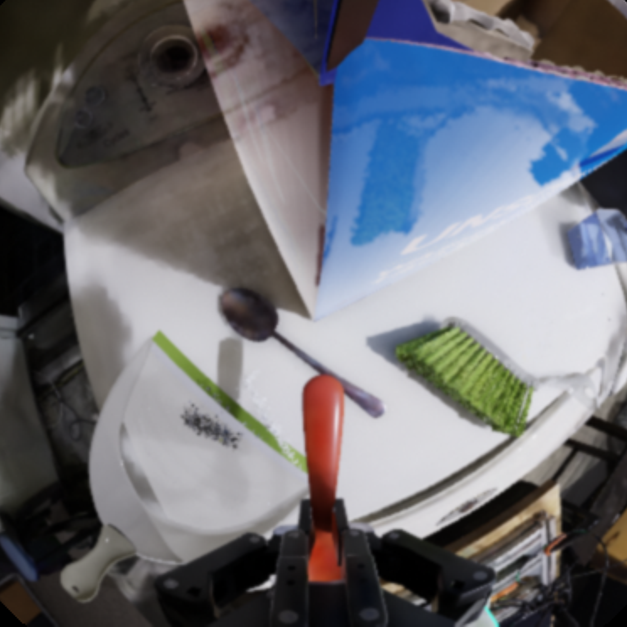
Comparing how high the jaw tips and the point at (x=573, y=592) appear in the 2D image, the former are higher.
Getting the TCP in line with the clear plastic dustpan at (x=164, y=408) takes 14.6 centimeters to the left and 4.2 centimeters up.
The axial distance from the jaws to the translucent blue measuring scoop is 5.4 centimeters.
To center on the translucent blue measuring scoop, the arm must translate right.
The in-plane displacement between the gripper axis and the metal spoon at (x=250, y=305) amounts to 6.2 centimeters to the left and 14.0 centimeters up.
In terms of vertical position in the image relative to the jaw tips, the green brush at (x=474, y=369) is further up.
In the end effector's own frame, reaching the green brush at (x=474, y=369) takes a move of 12.9 centimeters to the right, 8.2 centimeters up and 5.7 centimeters forward.
